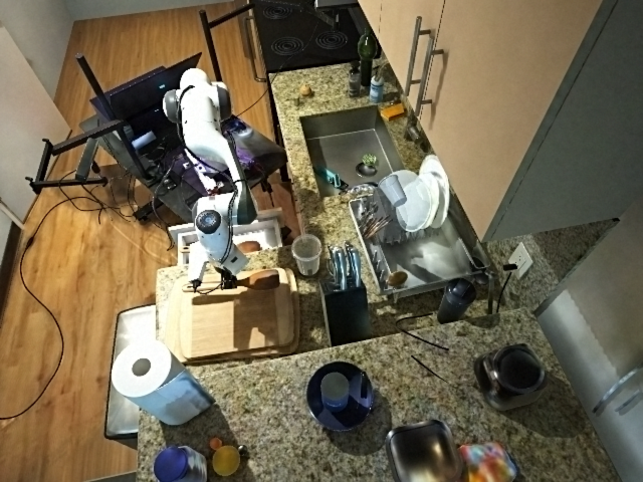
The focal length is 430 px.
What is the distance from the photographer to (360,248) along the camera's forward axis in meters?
1.602

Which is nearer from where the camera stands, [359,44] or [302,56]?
[359,44]

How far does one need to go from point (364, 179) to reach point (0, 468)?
2.158m

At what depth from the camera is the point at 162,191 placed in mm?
1944

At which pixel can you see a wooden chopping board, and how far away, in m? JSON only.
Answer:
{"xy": [174, 298], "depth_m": 1.482}

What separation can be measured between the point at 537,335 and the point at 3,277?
109.72 inches

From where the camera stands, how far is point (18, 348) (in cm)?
230.4

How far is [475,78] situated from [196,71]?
955mm

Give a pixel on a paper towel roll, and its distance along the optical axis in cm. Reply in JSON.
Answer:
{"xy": [141, 364], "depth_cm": 99.2}

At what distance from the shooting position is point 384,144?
2080 millimetres

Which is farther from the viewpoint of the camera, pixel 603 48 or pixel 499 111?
pixel 499 111

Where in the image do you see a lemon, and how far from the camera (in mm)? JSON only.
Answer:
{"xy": [228, 465], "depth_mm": 1046}

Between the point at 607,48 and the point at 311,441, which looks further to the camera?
the point at 311,441

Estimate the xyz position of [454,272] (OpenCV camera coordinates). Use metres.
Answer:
(0.471, 0.112, 1.511)

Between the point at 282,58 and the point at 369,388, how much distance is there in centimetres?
182.0

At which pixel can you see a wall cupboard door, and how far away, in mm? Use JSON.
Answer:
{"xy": [472, 107], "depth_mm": 828}

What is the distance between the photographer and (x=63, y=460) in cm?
198.8

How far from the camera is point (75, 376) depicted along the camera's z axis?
2.213 metres

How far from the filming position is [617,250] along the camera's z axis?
3.116 ft

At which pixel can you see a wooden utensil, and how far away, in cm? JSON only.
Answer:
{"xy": [263, 281], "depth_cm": 143.1}

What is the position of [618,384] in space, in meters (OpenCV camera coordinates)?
(0.699, 0.337, 1.004)

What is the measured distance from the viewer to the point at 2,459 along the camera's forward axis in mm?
1997
